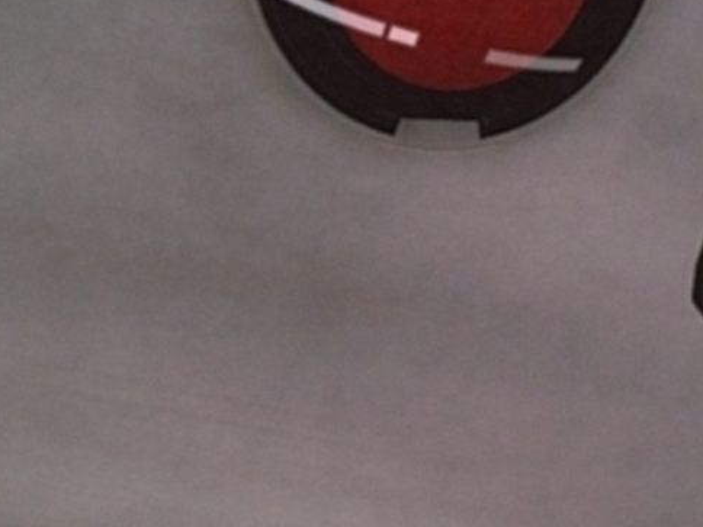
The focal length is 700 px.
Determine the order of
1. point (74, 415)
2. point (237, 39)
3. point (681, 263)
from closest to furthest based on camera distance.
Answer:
point (237, 39)
point (681, 263)
point (74, 415)

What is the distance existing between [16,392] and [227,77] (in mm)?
95

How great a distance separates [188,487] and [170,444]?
1.6 centimetres

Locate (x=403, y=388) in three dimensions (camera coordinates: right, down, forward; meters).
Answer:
(0.012, 0.029, 0.162)

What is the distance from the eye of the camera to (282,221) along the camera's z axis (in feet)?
0.446

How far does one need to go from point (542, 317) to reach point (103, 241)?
9.1 centimetres

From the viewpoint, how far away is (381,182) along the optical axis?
0.130 m

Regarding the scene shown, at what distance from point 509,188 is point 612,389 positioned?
61 millimetres

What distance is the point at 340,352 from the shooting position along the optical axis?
156mm

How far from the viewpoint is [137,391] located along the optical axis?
164mm

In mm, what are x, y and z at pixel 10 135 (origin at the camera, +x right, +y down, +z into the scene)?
(-61, -23, 127)

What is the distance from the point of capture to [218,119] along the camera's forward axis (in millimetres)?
124

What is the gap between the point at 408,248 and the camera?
0.139 m

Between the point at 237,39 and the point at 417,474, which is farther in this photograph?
the point at 417,474

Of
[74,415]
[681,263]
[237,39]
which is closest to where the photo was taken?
[237,39]

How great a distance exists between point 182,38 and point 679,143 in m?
0.089

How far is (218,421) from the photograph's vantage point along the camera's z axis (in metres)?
0.170

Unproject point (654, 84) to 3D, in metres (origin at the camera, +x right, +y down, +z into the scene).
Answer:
(0.052, -0.031, 0.117)

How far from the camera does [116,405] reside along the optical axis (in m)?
0.167

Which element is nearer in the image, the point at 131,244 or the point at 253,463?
the point at 131,244

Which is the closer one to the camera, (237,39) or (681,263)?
(237,39)

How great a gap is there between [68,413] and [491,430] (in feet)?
0.329

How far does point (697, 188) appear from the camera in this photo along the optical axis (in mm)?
129
